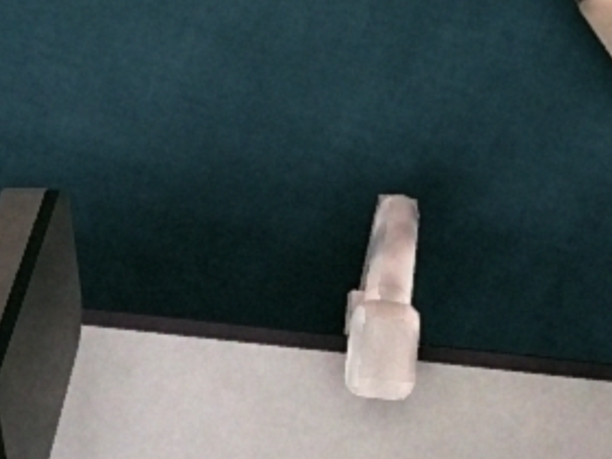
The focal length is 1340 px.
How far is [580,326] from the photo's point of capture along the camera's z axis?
279 millimetres

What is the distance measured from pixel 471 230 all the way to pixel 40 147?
0.086m

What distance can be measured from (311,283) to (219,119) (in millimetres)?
42

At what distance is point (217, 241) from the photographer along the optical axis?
0.882 feet

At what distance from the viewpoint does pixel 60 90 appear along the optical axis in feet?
0.823

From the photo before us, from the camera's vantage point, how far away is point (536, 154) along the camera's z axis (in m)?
0.256

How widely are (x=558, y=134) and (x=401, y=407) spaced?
0.062 m

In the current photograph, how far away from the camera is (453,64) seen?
246 mm

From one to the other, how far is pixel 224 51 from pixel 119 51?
19 millimetres

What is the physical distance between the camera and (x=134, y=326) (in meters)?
0.229

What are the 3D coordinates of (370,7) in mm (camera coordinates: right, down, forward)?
(12, -40, 240)

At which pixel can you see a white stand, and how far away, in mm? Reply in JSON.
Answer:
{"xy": [383, 313], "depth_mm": 222}

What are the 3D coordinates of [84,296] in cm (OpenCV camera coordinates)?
(-4.5, 1.4, 27.7)

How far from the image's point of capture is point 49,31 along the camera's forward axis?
24.4 cm

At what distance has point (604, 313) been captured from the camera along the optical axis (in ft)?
0.908
